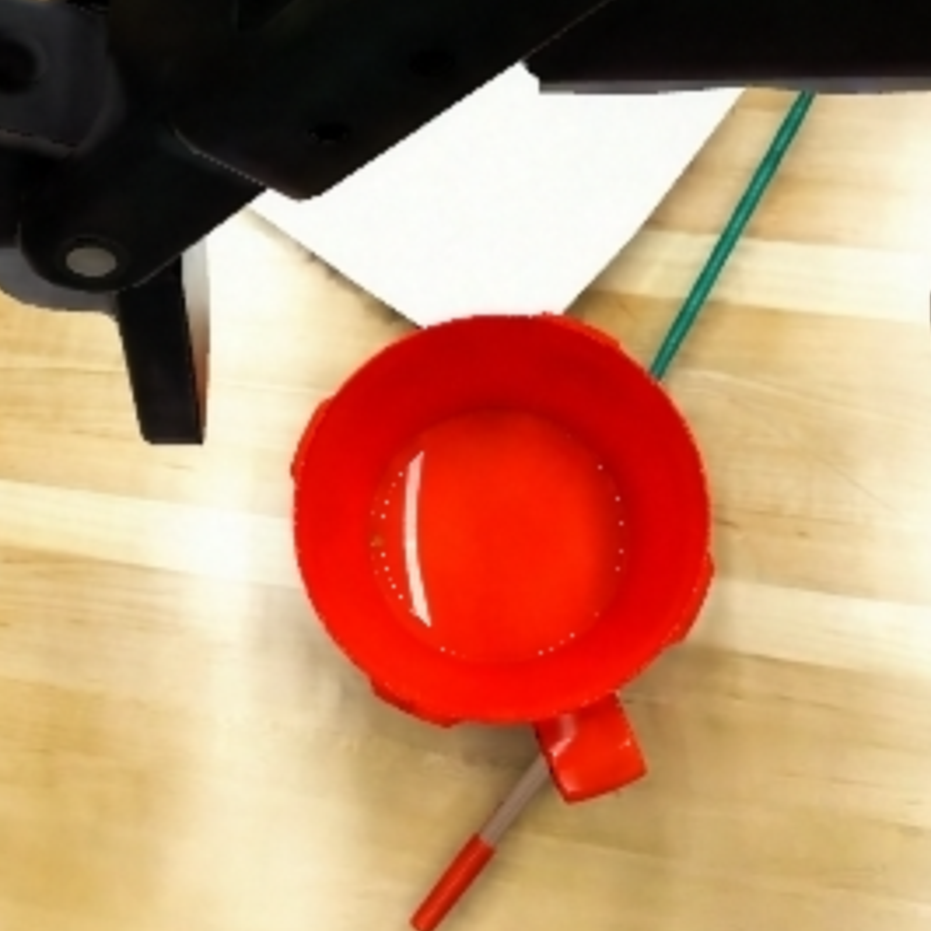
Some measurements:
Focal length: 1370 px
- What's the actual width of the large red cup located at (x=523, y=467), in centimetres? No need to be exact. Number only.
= 14
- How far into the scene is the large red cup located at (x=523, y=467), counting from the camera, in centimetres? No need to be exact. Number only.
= 53
